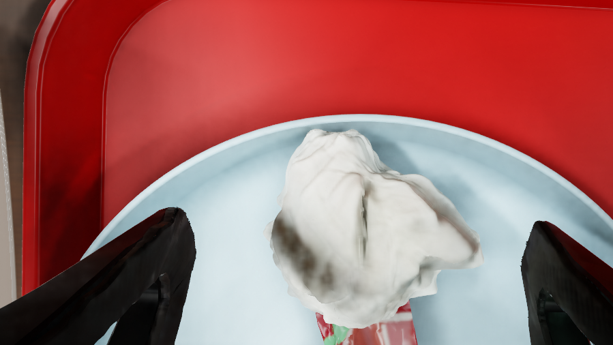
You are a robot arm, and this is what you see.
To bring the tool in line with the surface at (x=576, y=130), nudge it right.
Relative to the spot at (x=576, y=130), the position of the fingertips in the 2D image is lower.
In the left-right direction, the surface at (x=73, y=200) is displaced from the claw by 8.6 centimeters left.
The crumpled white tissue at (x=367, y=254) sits 1.2 centimeters from the gripper's fingertips.
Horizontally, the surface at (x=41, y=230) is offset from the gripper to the left.
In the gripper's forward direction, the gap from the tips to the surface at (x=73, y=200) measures 3.3 centimeters.
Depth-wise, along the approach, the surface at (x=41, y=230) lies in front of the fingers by 2.4 centimeters.
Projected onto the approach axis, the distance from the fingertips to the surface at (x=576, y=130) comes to 5.2 centimeters.
